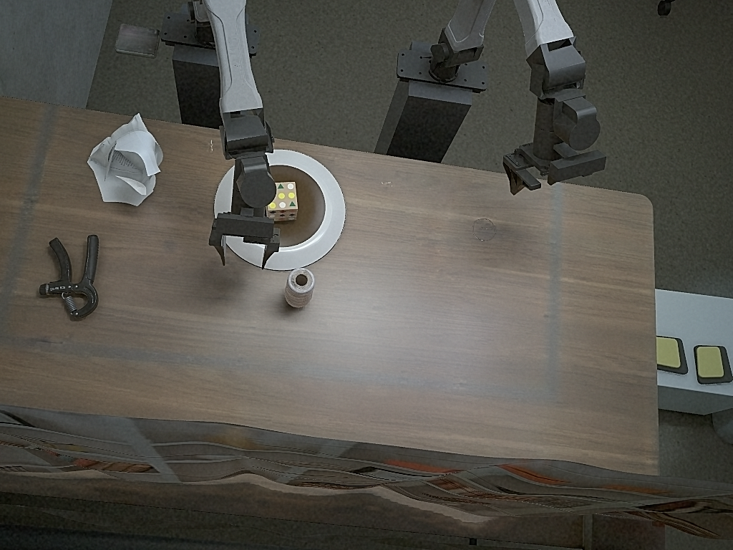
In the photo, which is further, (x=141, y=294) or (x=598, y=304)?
(x=598, y=304)

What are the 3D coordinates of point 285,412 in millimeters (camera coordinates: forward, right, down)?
(1402, -148, 251)

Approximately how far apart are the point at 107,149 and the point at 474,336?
0.790m

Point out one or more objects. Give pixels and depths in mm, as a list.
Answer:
- crumpled white paper [141,155]: 1379 mm
- white thread spool [298,298]: 1407 mm
- black grip strengthener [84,288]: 1397 mm

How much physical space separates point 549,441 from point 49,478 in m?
0.899

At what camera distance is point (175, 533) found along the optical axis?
6.939ft

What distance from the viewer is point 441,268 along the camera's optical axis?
1.536m

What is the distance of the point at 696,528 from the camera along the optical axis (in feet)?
4.017

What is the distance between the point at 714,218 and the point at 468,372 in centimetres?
163.0

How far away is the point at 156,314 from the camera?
1.423 meters

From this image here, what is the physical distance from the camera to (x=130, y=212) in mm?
1476

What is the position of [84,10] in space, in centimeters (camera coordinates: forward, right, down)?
(232.0, -85.1, -79.7)

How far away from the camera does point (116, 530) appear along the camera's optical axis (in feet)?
6.876

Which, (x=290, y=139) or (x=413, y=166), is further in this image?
(x=290, y=139)

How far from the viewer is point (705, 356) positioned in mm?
2168

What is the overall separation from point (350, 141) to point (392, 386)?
1.305 meters

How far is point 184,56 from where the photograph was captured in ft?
5.249
